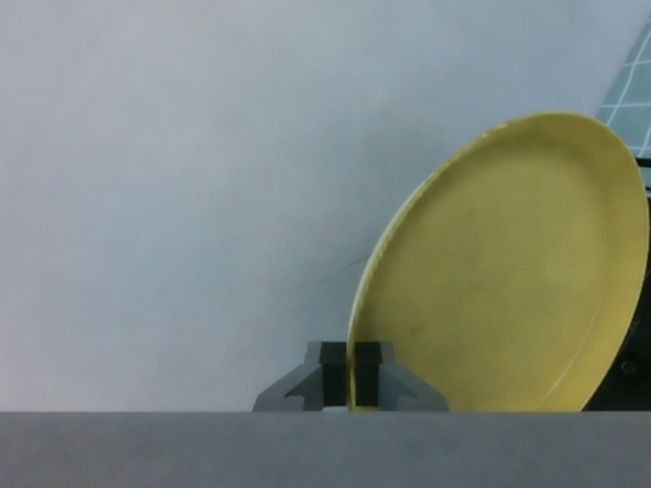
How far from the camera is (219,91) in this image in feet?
0.73

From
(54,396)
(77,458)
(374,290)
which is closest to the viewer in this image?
(77,458)

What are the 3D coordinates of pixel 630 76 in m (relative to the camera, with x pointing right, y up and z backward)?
(0.346, 0.190, -0.357)

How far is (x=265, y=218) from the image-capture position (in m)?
0.26

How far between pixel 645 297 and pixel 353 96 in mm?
316

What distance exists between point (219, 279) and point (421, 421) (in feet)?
0.71

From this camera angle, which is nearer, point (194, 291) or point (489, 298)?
point (489, 298)

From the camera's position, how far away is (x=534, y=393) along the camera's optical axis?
19.4cm

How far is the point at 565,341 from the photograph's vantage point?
195mm

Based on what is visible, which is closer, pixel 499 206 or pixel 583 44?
pixel 499 206

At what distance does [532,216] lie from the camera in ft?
0.52

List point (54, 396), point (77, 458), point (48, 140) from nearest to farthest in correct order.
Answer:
point (77, 458) → point (48, 140) → point (54, 396)

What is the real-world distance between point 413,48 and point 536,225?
18.3 cm

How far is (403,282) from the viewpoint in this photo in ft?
0.46

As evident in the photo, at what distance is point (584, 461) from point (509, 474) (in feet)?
0.05

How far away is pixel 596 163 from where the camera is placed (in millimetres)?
154

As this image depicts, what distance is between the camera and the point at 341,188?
0.913ft

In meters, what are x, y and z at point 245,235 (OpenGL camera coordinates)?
(-0.060, 0.006, -0.259)

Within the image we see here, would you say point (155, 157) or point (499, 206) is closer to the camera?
point (499, 206)

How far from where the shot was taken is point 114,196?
0.22 meters

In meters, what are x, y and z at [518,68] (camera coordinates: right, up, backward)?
(0.187, 0.169, -0.313)

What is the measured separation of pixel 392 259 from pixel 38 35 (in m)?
0.21

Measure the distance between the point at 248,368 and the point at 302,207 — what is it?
15.2 centimetres
